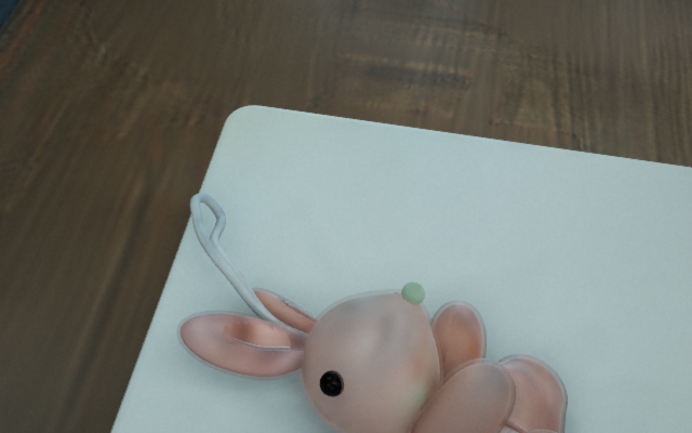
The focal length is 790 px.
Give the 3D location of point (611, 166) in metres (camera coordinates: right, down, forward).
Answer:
(0.077, -0.015, 0.230)

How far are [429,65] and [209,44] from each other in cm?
11.6

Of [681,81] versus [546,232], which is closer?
[546,232]

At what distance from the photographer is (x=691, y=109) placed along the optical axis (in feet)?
1.292

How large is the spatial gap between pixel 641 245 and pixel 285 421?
106 millimetres

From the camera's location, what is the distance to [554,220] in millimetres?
217

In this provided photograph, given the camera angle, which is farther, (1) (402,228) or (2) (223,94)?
(2) (223,94)

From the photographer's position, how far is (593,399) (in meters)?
0.184

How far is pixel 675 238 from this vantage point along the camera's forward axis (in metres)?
0.214

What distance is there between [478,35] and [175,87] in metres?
0.163

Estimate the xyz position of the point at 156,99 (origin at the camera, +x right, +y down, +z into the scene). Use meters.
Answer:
(-0.093, -0.057, 0.387)

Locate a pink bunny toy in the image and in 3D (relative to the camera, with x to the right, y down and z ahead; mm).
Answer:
(364, 342), at (4, 24, 149)

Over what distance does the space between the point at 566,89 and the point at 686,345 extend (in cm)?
23.0

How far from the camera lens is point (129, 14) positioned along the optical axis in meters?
0.427

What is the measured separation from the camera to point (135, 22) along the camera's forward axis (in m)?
0.423

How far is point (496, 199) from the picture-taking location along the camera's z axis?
0.724ft

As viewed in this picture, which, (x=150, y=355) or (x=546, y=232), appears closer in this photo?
(x=150, y=355)

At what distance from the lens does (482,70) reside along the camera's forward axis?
407 mm
